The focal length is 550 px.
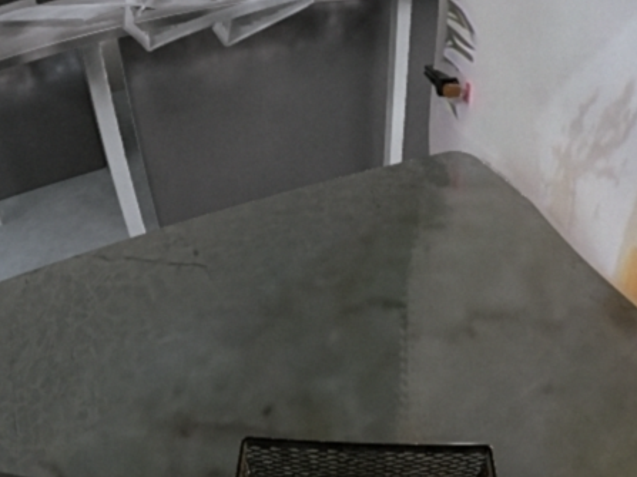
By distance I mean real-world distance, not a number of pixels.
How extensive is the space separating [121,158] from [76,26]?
0.339m

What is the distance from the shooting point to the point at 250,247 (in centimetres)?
45.8

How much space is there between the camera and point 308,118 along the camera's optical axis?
1.607 meters

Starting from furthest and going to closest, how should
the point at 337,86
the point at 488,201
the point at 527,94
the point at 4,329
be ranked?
the point at 337,86 > the point at 488,201 > the point at 527,94 > the point at 4,329

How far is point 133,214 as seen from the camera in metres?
1.375

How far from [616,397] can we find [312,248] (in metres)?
0.262

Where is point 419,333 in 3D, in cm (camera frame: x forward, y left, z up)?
(37.7, -7.0, -6.7)

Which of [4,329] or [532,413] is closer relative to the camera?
[532,413]

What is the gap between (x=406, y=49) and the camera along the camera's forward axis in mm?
1444

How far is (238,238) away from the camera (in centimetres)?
46.7

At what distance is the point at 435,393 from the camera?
336mm

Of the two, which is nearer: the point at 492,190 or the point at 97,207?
the point at 492,190

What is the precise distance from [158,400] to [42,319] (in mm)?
138

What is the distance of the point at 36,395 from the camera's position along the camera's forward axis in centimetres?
34.3

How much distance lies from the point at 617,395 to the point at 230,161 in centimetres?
139.1

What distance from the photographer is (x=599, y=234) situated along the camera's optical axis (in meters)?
0.408

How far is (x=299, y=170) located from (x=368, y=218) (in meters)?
1.242

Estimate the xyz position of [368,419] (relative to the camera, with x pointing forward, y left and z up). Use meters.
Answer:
(0.324, -0.030, -0.111)

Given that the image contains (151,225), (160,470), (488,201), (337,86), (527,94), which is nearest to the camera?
(160,470)

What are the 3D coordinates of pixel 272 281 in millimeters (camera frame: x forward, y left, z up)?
(424, 35, -33)

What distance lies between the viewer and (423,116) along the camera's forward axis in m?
1.755

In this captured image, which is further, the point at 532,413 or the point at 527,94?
the point at 527,94

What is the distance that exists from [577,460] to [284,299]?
0.235m
